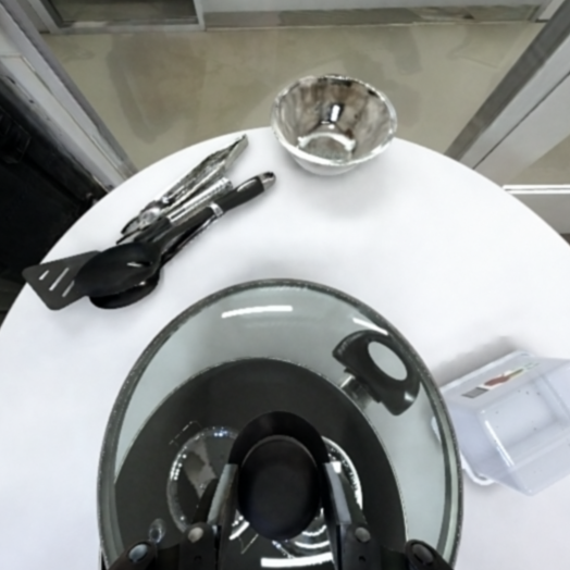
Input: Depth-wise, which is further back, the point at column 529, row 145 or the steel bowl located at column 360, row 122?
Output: The point at column 529, row 145
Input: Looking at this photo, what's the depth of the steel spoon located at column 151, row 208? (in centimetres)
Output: 39.0 cm
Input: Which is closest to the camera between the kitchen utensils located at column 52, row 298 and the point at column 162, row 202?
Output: The kitchen utensils located at column 52, row 298
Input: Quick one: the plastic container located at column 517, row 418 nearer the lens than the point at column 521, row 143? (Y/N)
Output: Y
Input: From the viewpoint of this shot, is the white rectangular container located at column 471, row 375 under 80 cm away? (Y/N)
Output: Y
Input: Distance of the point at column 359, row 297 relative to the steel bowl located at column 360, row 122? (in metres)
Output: 0.319 m
